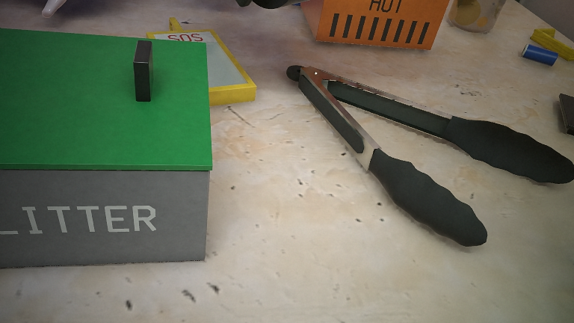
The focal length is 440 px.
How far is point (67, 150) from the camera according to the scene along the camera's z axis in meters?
0.20

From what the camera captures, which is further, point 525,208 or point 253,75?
point 253,75

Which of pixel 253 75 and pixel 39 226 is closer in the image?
pixel 39 226

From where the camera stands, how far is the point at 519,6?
0.77 meters

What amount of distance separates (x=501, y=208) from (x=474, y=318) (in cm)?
11.4

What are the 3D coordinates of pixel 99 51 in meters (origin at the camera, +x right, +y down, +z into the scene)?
(-0.118, -0.069, 0.278)

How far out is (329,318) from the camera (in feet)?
0.80

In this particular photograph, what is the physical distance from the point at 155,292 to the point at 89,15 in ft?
1.21

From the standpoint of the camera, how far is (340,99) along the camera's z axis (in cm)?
42.6

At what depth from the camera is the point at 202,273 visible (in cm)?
25.5

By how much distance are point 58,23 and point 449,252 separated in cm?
43.4

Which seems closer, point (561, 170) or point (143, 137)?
point (143, 137)

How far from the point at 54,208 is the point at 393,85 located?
13.98 inches

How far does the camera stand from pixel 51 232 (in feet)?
0.74

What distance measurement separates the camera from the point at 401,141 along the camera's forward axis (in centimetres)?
39.0

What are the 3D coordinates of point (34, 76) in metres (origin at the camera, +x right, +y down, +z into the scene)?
(-0.140, -0.047, 0.246)

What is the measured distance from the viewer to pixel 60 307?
0.741 feet
